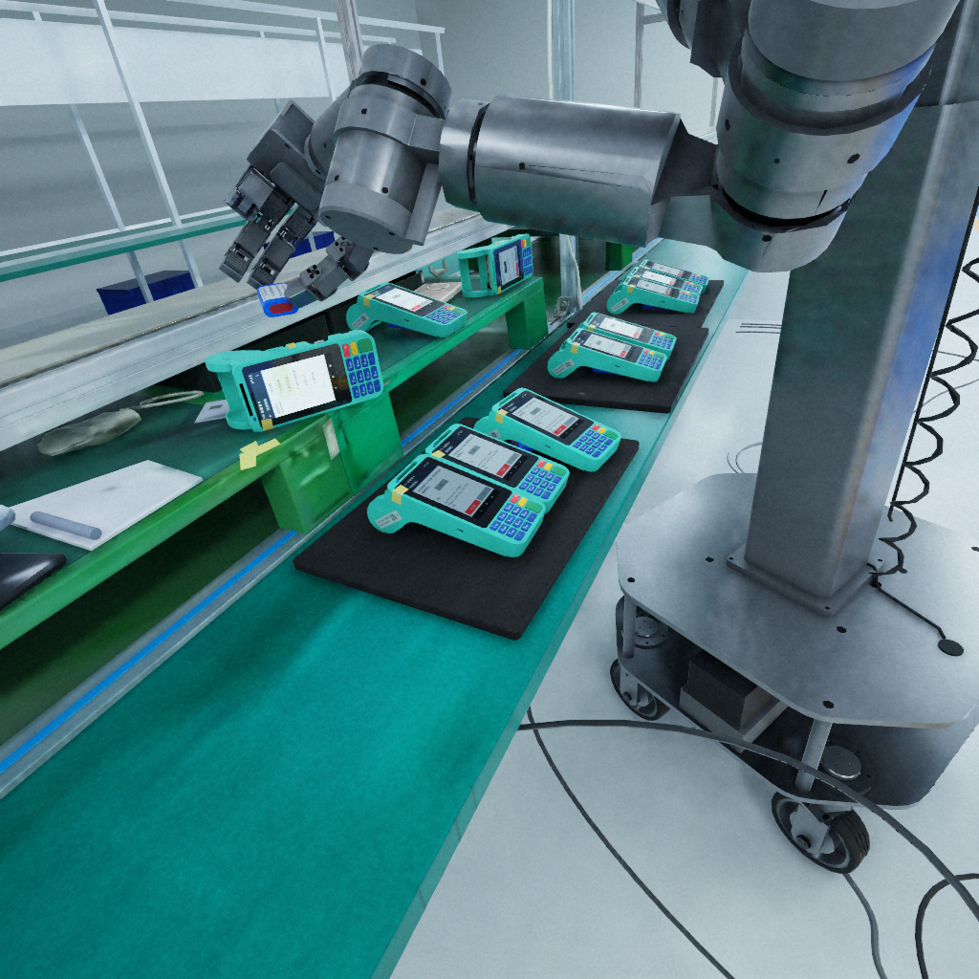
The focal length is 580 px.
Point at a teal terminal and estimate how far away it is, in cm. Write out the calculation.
Position in the image: (391, 303)
Opposite edges: (352, 305), (466, 313)
Apparent size = sqrt((466 - 352)^2 + (313 - 305)^2) = 114 px
Actual size ≈ 16.9 cm
Depth = focal length * actual size / apparent size = 580 * 16.9 / 114 = 86.0 cm
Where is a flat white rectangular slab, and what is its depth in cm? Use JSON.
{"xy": [107, 504], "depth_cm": 50.6}
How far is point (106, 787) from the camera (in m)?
0.403
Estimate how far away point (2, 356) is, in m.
0.638
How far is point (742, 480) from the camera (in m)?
1.187
